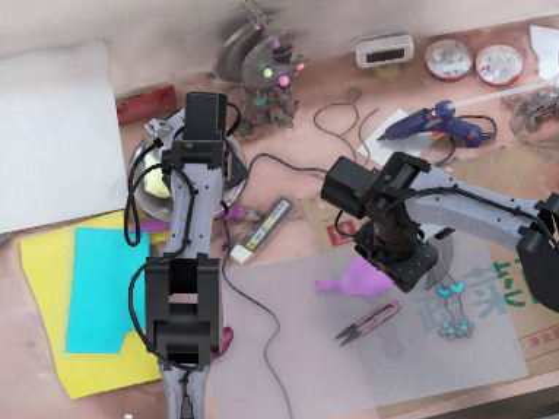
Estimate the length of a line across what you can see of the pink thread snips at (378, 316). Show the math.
True span: about 9.3 cm
Edges: (344, 339), (398, 303)
Span in the image = sqrt((398 - 344)^2 + (339 - 303)^2) = 65 px
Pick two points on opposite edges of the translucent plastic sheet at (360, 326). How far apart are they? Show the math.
True span: about 39.8 cm
Edges: (224, 354), (504, 297)
Span in the image = sqrt((504 - 224)^2 + (354 - 297)^2) = 286 px
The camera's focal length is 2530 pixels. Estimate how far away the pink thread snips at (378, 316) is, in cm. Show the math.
Depth = focal length * true span / span in the image = 2530 * 9.3 / 65 = 362.0 cm
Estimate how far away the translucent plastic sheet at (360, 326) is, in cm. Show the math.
Depth = focal length * true span / span in the image = 2530 * 39.8 / 286 = 352.1 cm
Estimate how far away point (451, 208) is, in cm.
316.6
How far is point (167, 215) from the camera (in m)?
3.549
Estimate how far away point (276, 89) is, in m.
3.597
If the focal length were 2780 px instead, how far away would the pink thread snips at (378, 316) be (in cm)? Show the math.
Depth = focal length * true span / span in the image = 2780 * 9.3 / 65 = 397.8 cm
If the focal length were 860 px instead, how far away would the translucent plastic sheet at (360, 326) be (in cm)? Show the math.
Depth = focal length * true span / span in the image = 860 * 39.8 / 286 = 119.7 cm
